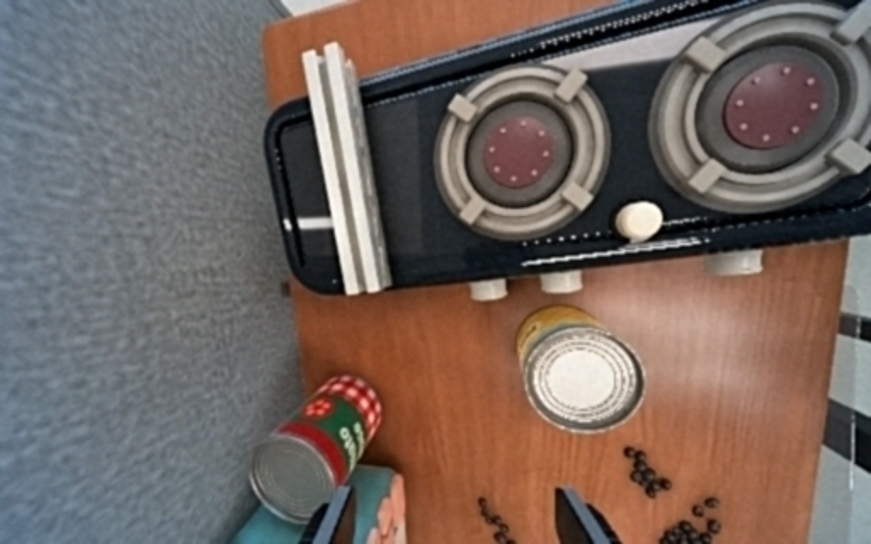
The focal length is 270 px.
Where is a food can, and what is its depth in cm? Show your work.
Pixel: (315, 470)
Edge pixels: (291, 415), (347, 477)
Apparent span = sqrt((347 - 291)^2 + (477 - 415)^2) = 84 px
True span: about 6.1 cm
Distance from the camera = focal length * true span / apparent span = 270 * 6.1 / 84 = 19.6 cm
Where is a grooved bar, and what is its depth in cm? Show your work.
Pixel: (334, 70)
Edge pixels: (325, 45), (371, 292)
Apparent span = sqrt((371 - 325)^2 + (292 - 45)^2) = 251 px
True span: about 13.3 cm
Distance from the camera = focal length * true span / apparent span = 270 * 13.3 / 251 = 14.3 cm
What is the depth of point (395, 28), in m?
0.209
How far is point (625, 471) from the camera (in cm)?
22.1
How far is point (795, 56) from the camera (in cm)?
11.9
